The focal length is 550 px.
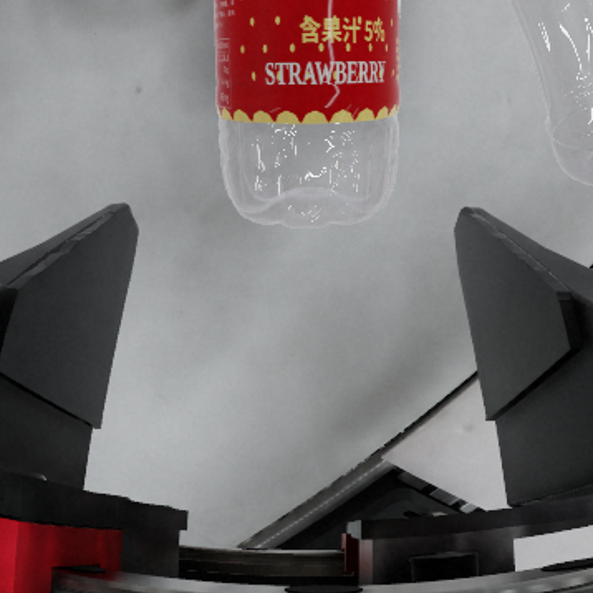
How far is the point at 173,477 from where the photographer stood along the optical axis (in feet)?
1.092

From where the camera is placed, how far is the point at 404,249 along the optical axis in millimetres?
244

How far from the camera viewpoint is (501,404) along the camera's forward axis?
118 mm

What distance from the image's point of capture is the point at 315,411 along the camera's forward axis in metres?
0.297

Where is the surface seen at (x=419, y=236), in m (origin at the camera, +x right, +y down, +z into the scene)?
(0.055, -0.026, 0.241)

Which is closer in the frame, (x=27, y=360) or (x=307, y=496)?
(x=27, y=360)

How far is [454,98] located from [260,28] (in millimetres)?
100

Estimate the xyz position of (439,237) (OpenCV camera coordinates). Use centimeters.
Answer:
(6.5, -2.6, 24.1)

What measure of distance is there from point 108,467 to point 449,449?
21.1cm

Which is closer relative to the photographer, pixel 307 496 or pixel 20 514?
pixel 20 514

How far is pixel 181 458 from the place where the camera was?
322mm

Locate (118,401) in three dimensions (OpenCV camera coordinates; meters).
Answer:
(-0.101, 0.062, 0.300)

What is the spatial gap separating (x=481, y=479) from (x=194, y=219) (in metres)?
0.235

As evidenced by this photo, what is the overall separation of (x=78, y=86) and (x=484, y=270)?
0.182 metres

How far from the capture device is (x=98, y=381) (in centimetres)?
13.0

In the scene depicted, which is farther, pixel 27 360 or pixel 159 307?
pixel 159 307

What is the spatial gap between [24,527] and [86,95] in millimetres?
218

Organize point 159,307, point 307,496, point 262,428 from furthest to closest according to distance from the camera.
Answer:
point 307,496 > point 262,428 > point 159,307

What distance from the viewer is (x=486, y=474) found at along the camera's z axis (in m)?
0.320

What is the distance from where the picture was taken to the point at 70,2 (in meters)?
0.190

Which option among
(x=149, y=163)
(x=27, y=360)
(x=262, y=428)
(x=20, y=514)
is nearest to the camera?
(x=20, y=514)

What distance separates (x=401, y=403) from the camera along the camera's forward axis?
29.3 centimetres

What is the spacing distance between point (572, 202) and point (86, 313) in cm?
21.2
